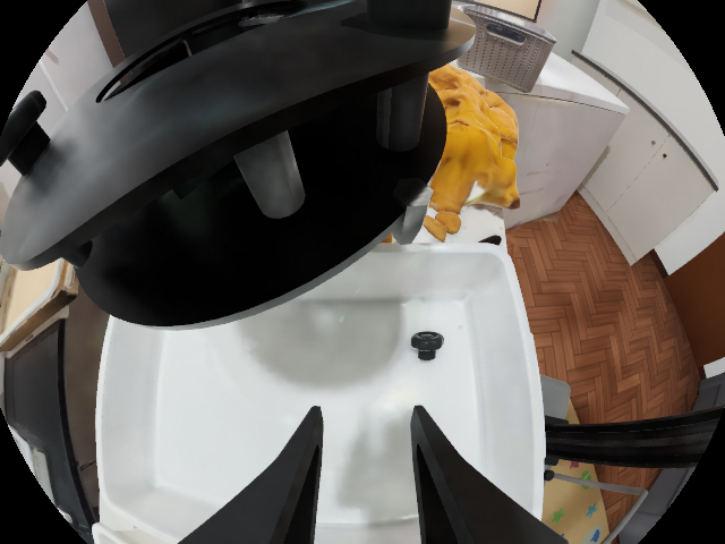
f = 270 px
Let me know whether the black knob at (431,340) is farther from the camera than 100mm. Yes
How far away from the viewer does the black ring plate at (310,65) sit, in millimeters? 30mm
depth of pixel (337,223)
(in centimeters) 7.0cm
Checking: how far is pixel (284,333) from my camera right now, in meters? 0.289m
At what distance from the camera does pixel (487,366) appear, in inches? 9.8in
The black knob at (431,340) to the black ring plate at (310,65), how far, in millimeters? 256mm
